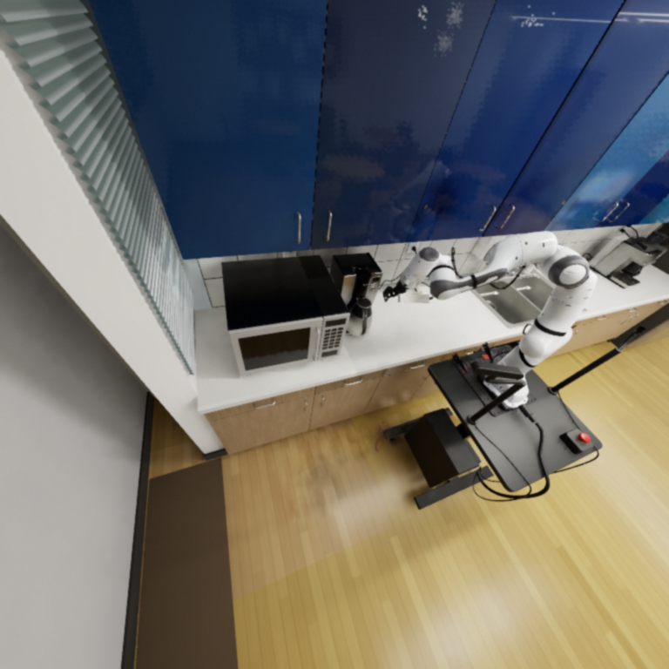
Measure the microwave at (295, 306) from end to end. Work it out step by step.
Actual span ≈ 50.6 cm
Opposite edges: (226, 320), (342, 297)
Span in pixels = √((342 - 226)² + (320 - 297)²) = 118 px
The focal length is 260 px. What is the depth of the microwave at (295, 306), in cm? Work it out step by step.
Depth = focal length × actual span / span in pixels = 260 × 50.6 / 118 = 111.5 cm
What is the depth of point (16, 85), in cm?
38.9
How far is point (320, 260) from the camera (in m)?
1.37
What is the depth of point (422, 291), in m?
1.86
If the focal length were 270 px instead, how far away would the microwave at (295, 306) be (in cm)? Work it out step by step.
Depth = focal length × actual span / span in pixels = 270 × 50.6 / 118 = 115.8 cm
